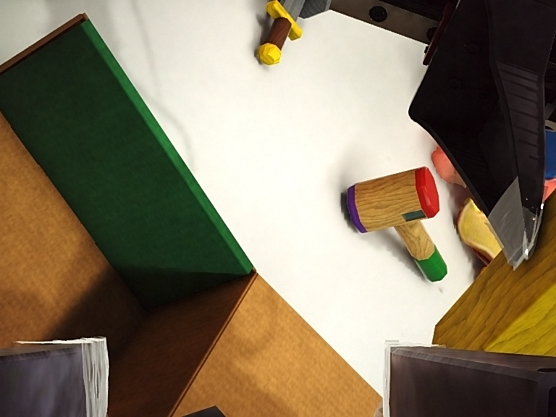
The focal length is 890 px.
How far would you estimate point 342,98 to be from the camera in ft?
2.757

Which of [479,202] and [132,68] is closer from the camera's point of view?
[479,202]

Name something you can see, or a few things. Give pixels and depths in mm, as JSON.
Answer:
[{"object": "mallet", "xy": [365, 200], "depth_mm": 752}, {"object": "sword", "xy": [291, 8], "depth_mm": 758}, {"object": "wooden toy", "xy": [413, 242], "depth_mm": 798}]

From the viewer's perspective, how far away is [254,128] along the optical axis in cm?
69.4

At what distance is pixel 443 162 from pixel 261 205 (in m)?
0.360

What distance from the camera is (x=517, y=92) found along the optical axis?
258 mm

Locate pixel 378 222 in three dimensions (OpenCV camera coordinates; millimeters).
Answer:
(85, 12, 757)

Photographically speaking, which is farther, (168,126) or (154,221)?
(168,126)

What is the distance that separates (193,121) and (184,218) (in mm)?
167

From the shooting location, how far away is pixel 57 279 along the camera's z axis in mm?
474

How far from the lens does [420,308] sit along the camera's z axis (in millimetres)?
829

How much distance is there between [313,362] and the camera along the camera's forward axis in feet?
1.564

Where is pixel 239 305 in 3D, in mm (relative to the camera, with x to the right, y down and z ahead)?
(-20, 50, 461)

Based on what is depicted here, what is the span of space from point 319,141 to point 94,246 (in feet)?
1.033

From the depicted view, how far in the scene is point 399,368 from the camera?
14.0 centimetres

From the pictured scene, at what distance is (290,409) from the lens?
1.464 feet

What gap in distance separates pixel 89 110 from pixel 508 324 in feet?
0.934

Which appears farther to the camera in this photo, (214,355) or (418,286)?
(418,286)
